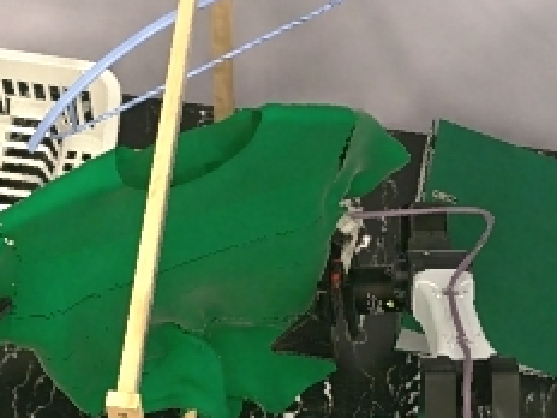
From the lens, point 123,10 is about 1.73 m away.
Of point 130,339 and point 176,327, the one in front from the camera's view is point 130,339.
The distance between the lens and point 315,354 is 1.52 m.
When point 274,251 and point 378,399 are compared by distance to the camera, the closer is point 274,251.
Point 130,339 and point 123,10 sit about 0.81 m from each other.
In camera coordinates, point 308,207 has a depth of 1.37 m.
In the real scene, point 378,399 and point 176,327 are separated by 0.28 m, point to point.
